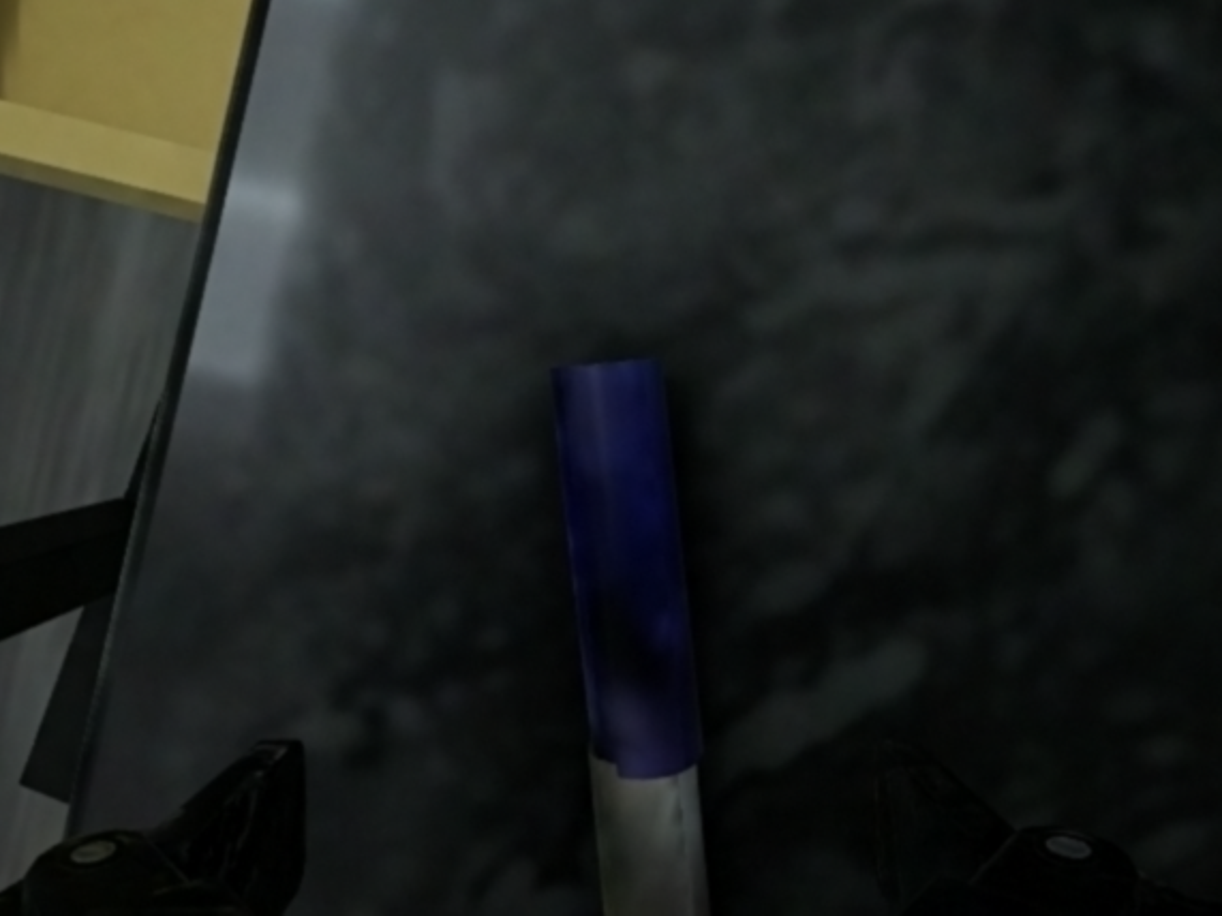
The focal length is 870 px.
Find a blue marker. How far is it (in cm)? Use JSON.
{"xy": [653, 703], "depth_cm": 12.9}
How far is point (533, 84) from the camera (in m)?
0.14
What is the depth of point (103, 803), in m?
0.15
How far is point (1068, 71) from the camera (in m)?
0.14
